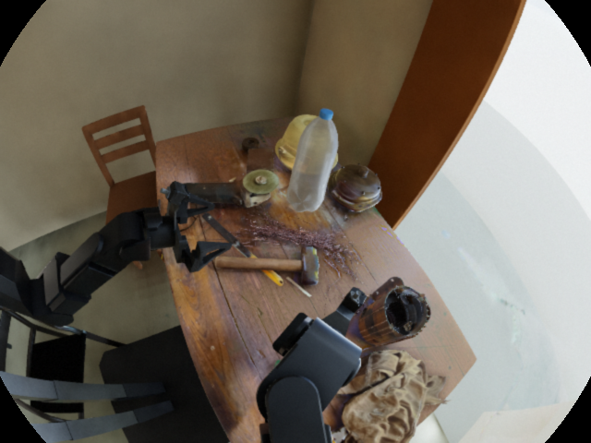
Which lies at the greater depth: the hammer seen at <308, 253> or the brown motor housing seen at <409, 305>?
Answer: hammer
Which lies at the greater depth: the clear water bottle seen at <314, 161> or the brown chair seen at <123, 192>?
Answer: brown chair
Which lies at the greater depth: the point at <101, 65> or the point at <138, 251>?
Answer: point at <101, 65>
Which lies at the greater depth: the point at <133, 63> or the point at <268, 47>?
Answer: point at <268, 47>
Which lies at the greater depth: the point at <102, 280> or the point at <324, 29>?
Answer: point at <324, 29>
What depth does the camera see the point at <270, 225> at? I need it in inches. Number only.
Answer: 26.0
